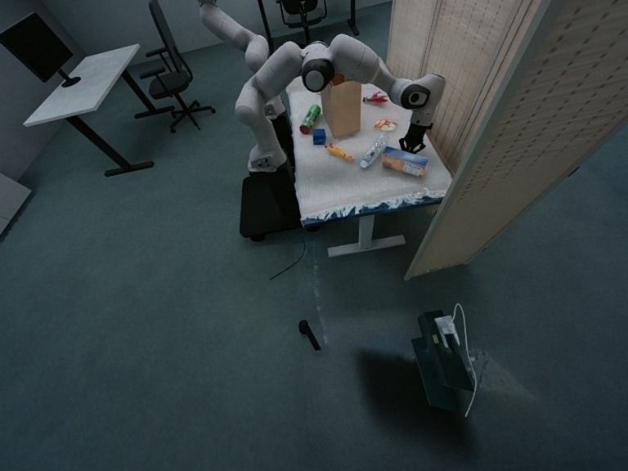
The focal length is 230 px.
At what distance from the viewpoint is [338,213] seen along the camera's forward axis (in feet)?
3.42

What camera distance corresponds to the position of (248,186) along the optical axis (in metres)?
2.05

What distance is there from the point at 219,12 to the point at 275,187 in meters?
0.88

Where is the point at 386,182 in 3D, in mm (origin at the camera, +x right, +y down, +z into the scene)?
(350, -255, 1095)

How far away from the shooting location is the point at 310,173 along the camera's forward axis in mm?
1204

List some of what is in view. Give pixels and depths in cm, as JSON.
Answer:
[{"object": "clear plastic bottle", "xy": [370, 158], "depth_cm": 112.1}, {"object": "cookie box", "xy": [414, 167], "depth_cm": 103.3}]

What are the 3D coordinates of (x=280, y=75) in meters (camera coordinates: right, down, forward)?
(-0.126, -0.608, 0.859)

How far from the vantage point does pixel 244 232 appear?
178.7 centimetres

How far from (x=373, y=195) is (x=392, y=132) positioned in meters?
0.47

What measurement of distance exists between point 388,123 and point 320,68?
64.2 cm

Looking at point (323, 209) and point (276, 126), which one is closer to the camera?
point (323, 209)

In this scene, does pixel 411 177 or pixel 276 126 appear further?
pixel 276 126

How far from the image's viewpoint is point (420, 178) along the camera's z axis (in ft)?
3.53

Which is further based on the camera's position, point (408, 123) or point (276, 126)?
point (276, 126)

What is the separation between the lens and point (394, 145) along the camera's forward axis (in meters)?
1.21

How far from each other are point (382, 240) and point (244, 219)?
3.648 ft

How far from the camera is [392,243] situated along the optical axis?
66.08 inches

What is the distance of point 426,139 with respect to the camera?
1202mm
